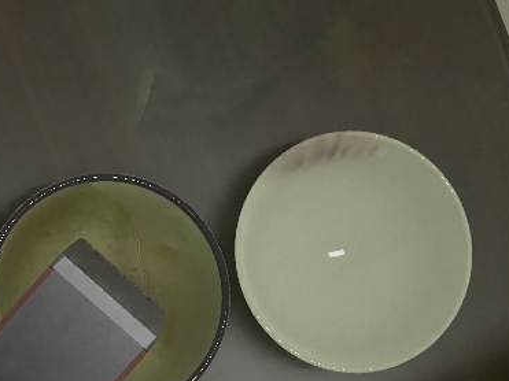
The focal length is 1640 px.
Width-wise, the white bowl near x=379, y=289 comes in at 113 millimetres.
